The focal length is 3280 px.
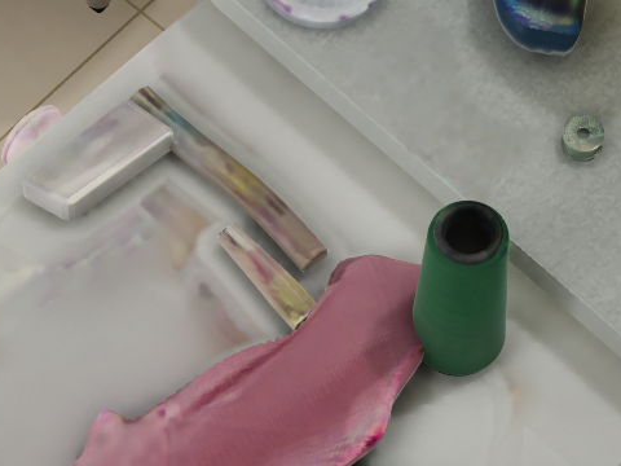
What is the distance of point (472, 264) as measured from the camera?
1.506 m

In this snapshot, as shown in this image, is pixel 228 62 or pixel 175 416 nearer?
pixel 175 416

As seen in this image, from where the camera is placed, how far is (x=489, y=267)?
1508 millimetres

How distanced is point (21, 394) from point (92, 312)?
0.181 ft

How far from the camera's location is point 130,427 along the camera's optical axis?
1556mm

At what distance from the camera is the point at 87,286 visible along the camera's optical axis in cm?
161.7

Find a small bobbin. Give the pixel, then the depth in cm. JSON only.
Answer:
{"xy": [585, 144], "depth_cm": 159.9}

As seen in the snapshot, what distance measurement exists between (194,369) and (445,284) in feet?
0.485

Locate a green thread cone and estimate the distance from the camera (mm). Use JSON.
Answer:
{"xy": [478, 264], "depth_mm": 1506}

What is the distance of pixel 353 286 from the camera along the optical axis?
159.2 centimetres

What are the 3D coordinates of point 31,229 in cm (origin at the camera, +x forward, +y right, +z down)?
(163.0, -13.9, -0.2)

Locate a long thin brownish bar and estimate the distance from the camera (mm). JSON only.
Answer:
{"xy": [208, 159], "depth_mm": 1636}

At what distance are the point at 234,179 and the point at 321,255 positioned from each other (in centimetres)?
5.9

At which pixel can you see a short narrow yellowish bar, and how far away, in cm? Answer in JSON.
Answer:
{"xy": [298, 299], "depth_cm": 159.9}

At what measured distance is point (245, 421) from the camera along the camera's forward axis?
155.8cm

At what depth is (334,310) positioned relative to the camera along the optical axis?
1586mm

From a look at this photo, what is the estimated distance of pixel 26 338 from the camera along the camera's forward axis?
5.260 feet

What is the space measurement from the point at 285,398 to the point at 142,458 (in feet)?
0.244

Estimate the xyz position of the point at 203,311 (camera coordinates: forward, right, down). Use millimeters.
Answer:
(1611, -52, 38)
